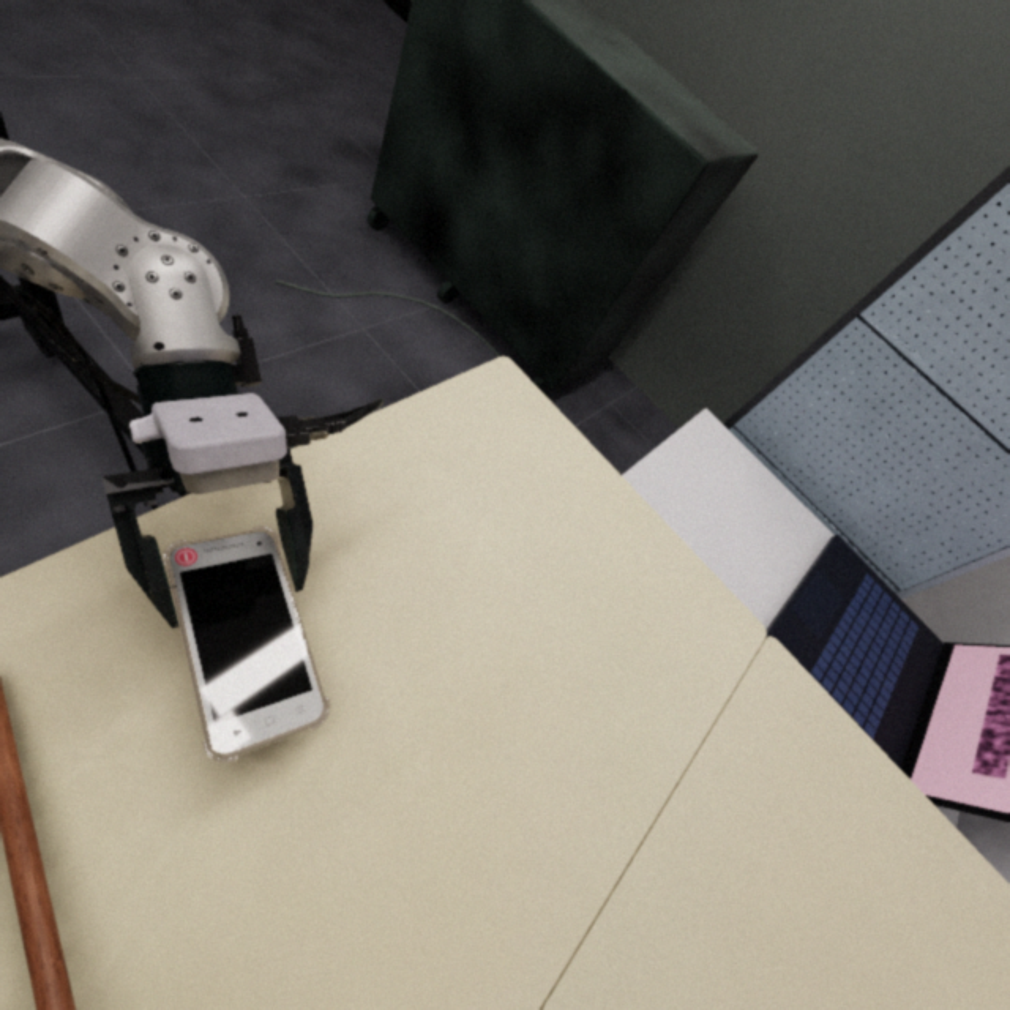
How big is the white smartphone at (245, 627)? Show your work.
True size ~ 12.6 cm
Edges: (225, 535), (270, 742)
Apparent size = sqrt((270 - 225)**2 + (742 - 535)**2) = 212 px
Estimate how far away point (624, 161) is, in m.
1.27
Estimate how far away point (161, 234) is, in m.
0.29
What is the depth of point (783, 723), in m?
0.51
